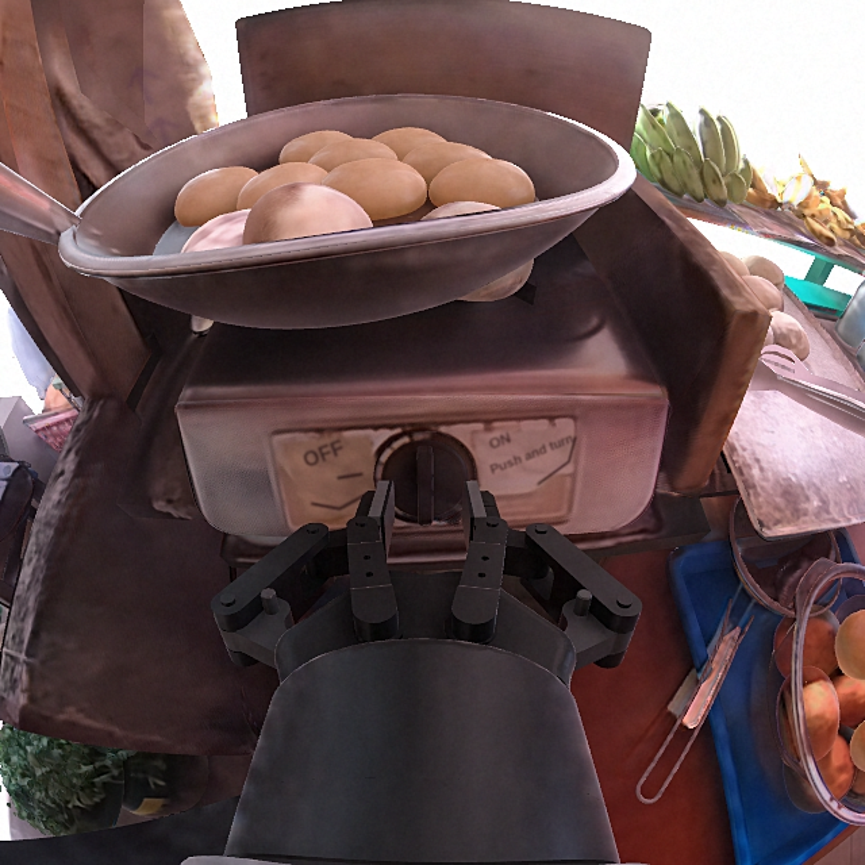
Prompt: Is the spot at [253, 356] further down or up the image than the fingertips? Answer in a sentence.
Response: In the image, the spot at [253, 356] appears further up.

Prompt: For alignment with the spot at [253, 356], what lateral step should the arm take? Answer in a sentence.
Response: For the fingers to line up with the spot at [253, 356], the hand should shift 10.7 centimeters left.

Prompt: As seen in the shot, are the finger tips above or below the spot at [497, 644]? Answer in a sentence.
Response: In the shot, the finger tips are above the spot at [497, 644].

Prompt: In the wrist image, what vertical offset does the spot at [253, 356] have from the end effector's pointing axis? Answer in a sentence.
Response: Relative to where the jaws point in the wrist view, the spot at [253, 356] is 6.2 centimeters up.

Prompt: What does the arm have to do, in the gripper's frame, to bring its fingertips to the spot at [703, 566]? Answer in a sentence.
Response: In the tool frame, the spot at [703, 566] is offset from the fingertips by 26.8 centimeters right, 14.2 centimeters down and 10.9 centimeters forward.

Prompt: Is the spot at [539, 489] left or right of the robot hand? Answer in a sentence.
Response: From the hand's current position, the spot at [539, 489] is to the right.

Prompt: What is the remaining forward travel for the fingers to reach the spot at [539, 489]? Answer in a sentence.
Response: Ignoring sideways offset, the spot at [539, 489] is ahead of the fingertips along the gripper's axis by 3.8 centimeters.

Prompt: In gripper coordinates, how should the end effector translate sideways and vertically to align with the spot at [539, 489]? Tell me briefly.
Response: Move 6.4 centimeters right and 1.2 centimeters down.

